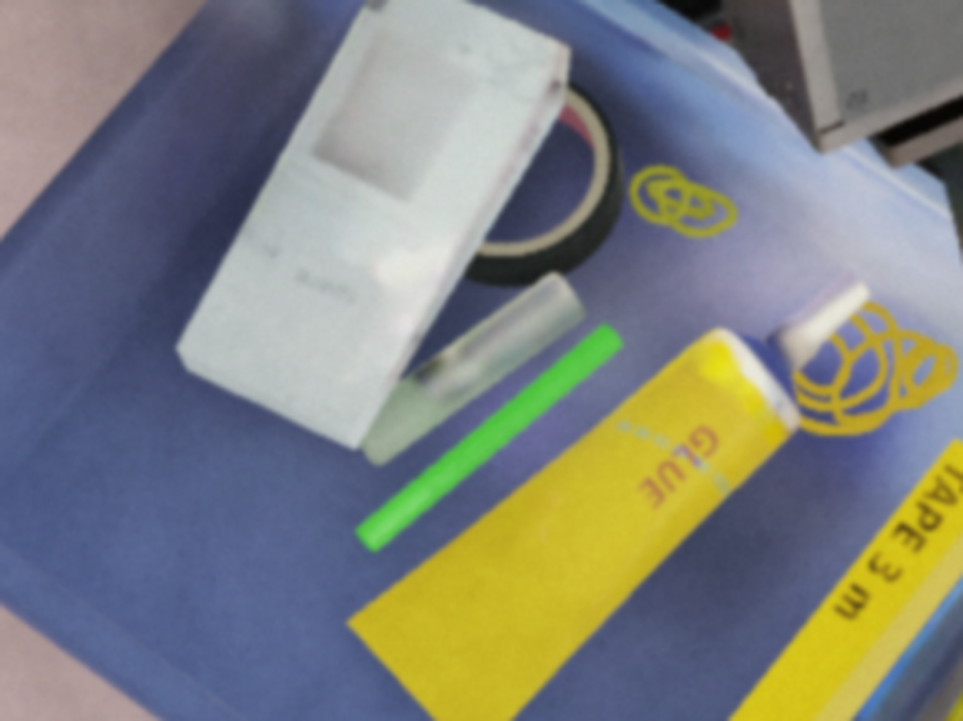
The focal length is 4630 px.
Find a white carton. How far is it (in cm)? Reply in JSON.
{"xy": [410, 58], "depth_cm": 115.4}
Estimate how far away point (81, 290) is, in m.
1.127
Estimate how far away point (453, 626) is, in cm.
110.2
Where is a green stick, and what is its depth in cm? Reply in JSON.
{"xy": [586, 357], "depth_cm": 113.4}
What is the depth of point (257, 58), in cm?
114.0
